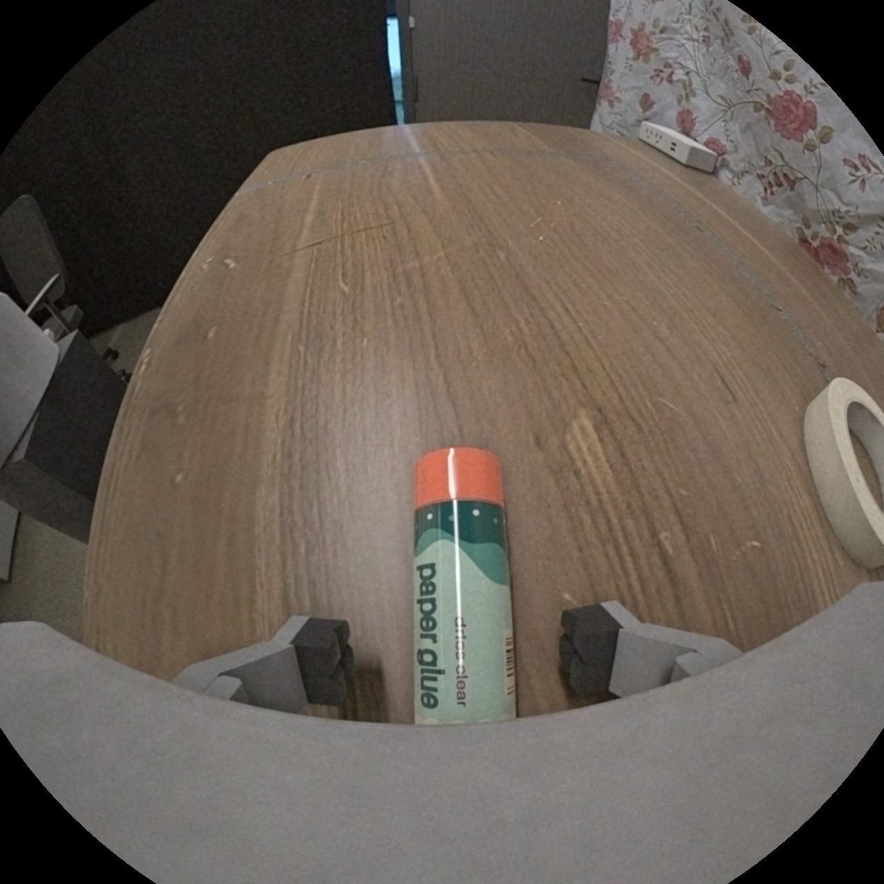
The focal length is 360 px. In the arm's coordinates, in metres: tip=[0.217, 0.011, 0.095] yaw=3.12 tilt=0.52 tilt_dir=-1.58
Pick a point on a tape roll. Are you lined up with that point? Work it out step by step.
Tape roll: at (833, 406)
Where the gripper would land: (455, 637)
Gap right in the image ≈ 0.208 m
Gap up in the image ≈ 0.065 m
Image right, in the arm's axes = (cos(yaw), sin(yaw)) = (cos(3.12), sin(3.12)) = (-1.000, 0.022)
Image up, in the arm's axes = (-sin(yaw), cos(yaw)) = (-0.022, -1.000)
Move = gap right * image right + gap up * image up = 0.208 * (-1.000, 0.022) + 0.065 * (-0.022, -1.000) = (-0.209, -0.060) m
Target = tip + move = (0.217, 0.011) + (-0.209, -0.060) = (0.008, -0.049) m
Length of the move = sqrt((-0.209)^2 + (-0.060)^2) = 0.217 m
Lined up (within 0.02 m)? 0.217 >= 0.02, so no
